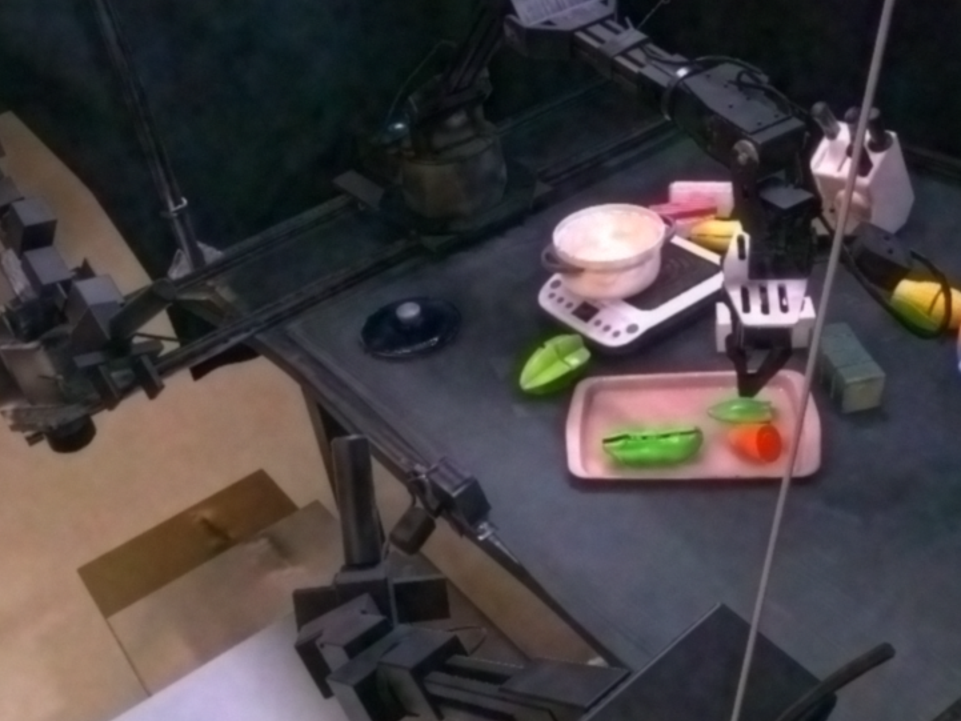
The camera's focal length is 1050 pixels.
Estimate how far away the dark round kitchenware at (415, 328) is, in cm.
122.7
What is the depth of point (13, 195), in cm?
101.0
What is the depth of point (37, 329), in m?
1.125
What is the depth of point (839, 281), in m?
1.125
